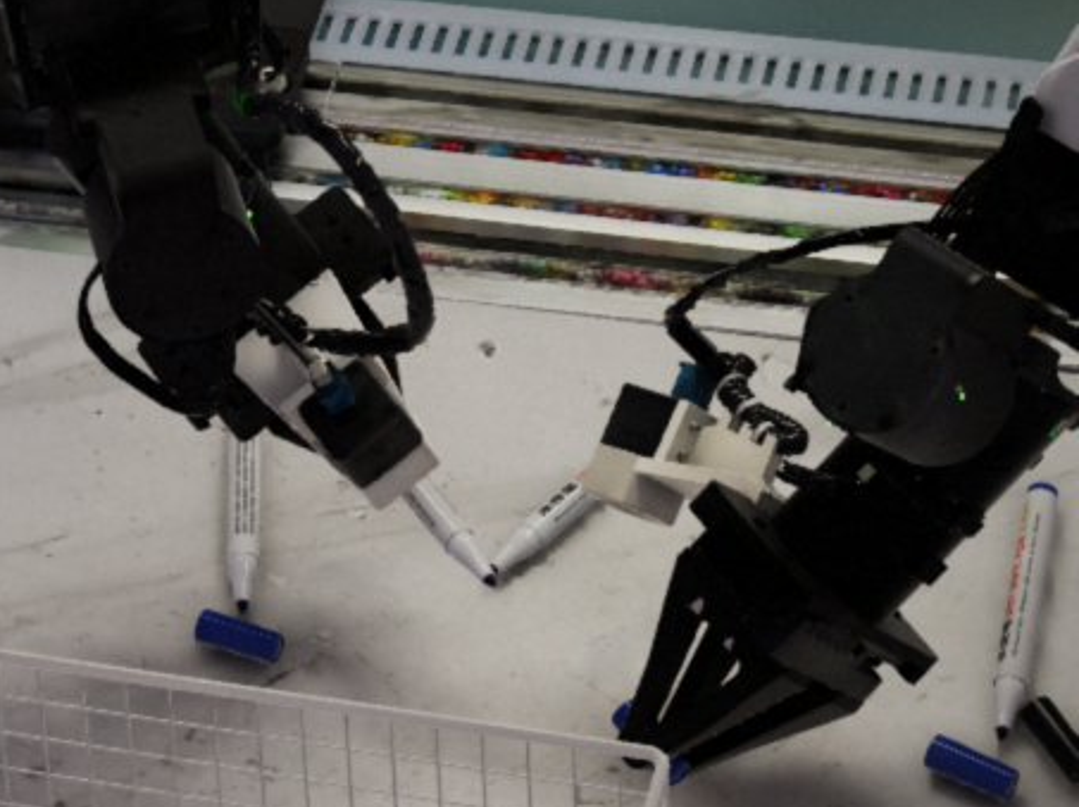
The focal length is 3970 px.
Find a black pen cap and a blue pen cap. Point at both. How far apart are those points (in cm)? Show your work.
Black pen cap: at (1063, 741), depth ≈ 151.2 cm
Blue pen cap: at (222, 629), depth ≈ 159.3 cm
Gap across the image ≈ 32.5 cm
Depth gap = 159.3 - 151.2 = 8.1 cm
Distance = sqrt(gap across the image^2 + depth gap^2) = sqrt(32.5^2 + 8.1^2) = 33.5 cm
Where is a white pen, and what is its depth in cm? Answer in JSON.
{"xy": [527, 541], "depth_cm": 160.9}
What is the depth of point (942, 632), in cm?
157.0
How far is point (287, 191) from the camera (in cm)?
177.7
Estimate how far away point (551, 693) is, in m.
1.57
